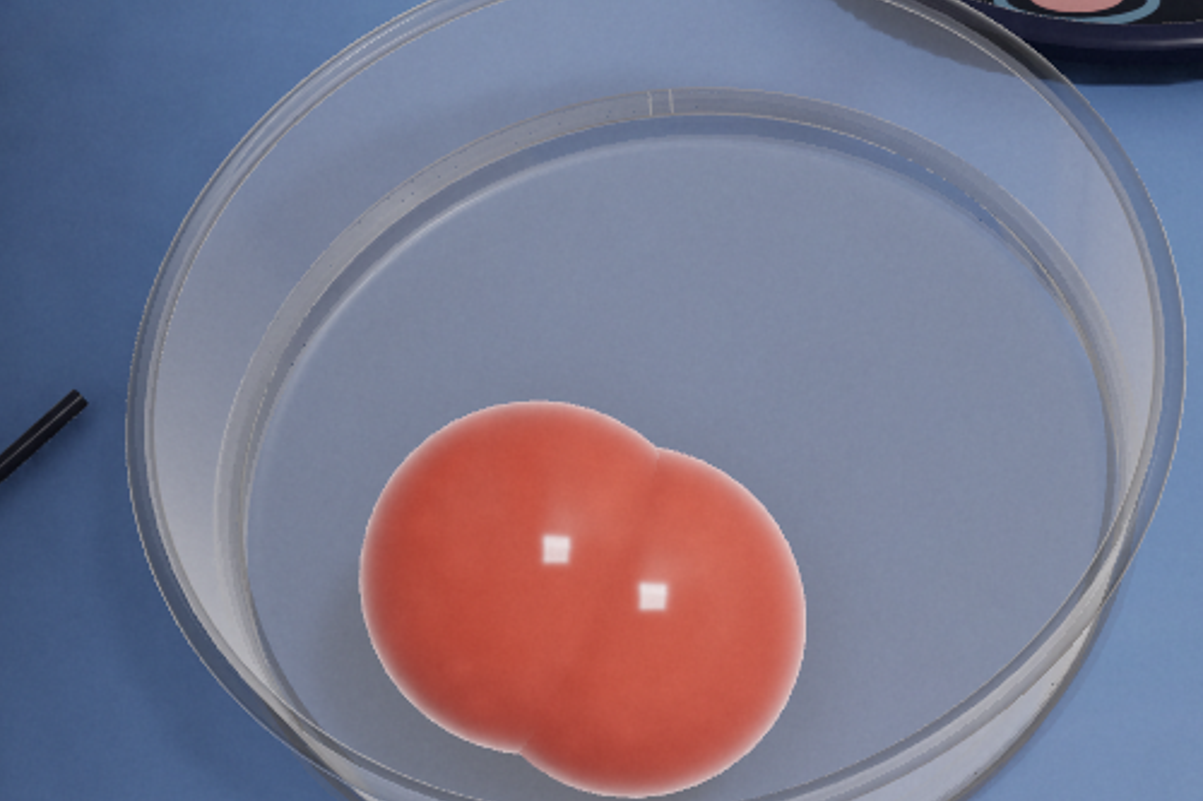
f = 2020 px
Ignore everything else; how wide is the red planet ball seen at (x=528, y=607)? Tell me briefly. roughly 51 millimeters
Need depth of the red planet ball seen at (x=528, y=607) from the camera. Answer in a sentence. The depth is 218 millimeters.
